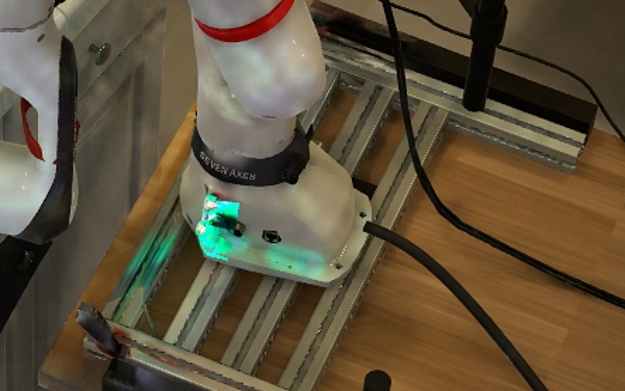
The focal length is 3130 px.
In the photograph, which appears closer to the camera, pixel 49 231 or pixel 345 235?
pixel 49 231

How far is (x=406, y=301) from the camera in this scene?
358.5cm

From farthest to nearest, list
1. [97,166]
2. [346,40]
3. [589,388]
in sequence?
1. [97,166]
2. [346,40]
3. [589,388]

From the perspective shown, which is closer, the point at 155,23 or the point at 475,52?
the point at 475,52

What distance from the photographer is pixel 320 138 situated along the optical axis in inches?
146.11

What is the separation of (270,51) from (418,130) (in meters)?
0.485

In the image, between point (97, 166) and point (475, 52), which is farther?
point (97, 166)

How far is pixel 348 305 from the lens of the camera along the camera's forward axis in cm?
353.3

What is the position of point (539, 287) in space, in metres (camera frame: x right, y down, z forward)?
(0.262, 0.106, 3.610)

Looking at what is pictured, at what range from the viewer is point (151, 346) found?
348.2cm

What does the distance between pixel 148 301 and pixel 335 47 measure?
0.419 metres

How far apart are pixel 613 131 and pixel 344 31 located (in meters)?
1.107

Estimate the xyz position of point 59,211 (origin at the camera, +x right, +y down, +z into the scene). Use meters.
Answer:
(-0.263, 0.017, 3.253)

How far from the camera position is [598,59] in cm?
485.1

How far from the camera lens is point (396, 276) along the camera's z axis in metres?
3.605

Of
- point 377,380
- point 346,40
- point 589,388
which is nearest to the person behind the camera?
point 377,380

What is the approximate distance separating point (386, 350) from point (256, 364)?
0.513 ft

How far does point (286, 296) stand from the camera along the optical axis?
353.5 cm

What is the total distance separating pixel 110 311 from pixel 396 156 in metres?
0.399

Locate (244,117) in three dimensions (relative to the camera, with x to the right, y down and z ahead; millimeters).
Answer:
(-74, -85, 3400)

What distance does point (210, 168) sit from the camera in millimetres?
3478

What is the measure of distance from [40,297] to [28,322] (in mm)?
36

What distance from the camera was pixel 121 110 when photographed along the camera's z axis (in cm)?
398.3
